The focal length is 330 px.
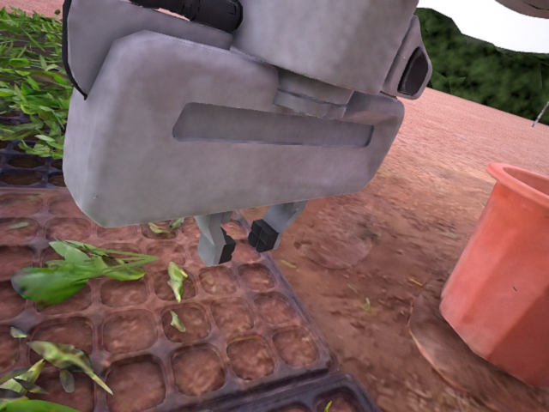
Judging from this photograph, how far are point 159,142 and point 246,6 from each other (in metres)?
0.06

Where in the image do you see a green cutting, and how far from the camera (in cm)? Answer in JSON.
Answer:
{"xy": [76, 263], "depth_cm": 26.5}

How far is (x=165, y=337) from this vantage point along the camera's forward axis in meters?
0.25

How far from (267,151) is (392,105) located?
0.09 m

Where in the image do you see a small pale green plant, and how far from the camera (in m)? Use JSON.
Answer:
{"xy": [175, 272], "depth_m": 0.303}

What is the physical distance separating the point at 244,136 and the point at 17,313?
0.22 meters

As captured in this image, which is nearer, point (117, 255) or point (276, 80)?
point (276, 80)

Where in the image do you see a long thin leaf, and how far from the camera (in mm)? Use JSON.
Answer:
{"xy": [75, 360], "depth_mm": 211}

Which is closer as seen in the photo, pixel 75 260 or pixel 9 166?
pixel 75 260

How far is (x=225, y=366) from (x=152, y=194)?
6.64 inches

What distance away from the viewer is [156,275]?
0.30m

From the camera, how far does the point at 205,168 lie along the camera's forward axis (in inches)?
5.62

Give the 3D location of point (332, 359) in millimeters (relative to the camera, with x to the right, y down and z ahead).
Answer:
(49, 130, 279)

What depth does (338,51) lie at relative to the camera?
0.13 meters

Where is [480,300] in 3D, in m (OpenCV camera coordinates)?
(0.232, 0.107, 0.369)

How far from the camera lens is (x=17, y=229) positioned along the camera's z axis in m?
0.30

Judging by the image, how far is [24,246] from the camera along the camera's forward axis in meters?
0.28

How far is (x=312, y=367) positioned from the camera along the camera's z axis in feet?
0.88

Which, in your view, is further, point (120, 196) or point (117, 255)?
point (117, 255)

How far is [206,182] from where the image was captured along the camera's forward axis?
14.7 cm
